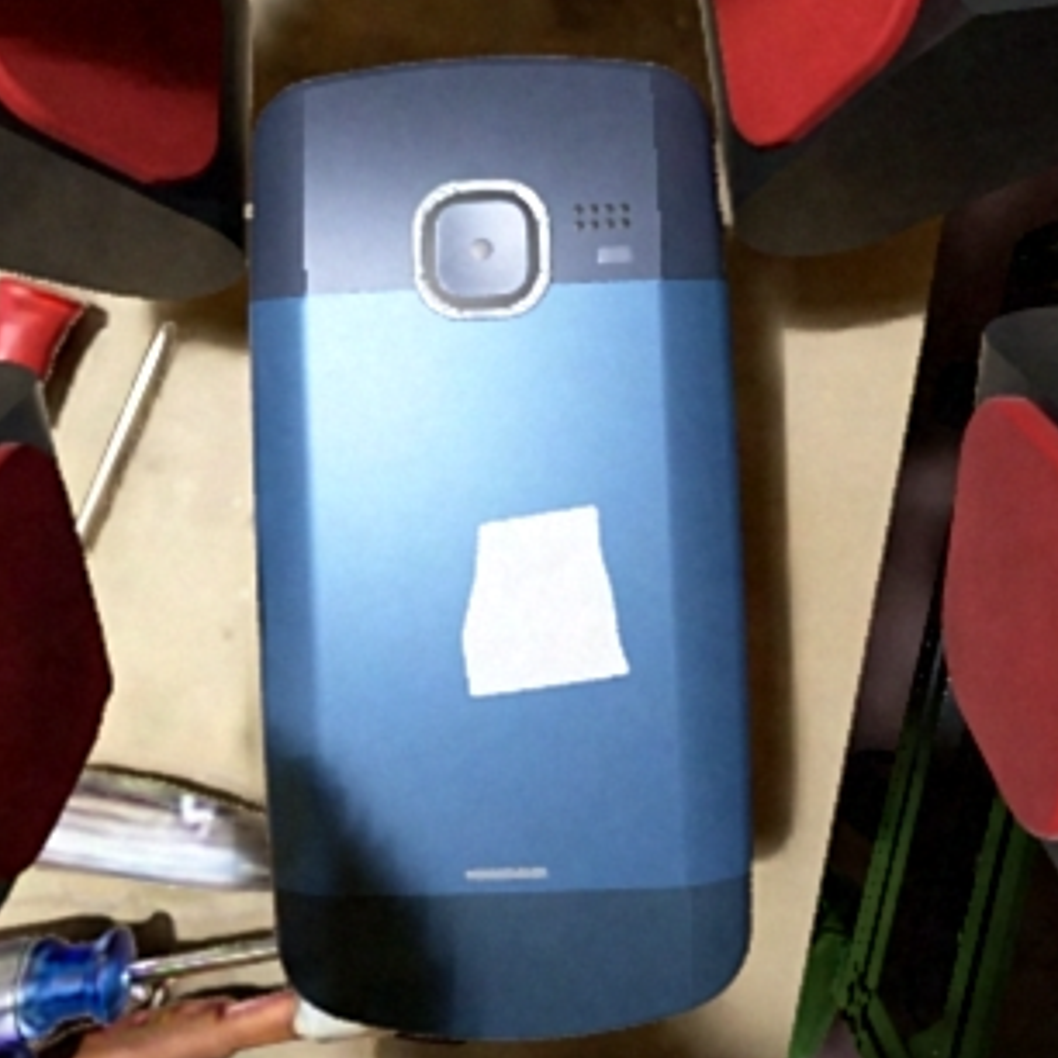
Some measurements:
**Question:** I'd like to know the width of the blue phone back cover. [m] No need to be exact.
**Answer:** My estimate is 0.06 metres.

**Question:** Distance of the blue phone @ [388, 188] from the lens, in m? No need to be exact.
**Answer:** Looks like 0.12 metres.

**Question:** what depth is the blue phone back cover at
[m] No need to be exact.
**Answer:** Roughly 0.11 metres from the viewpoint.

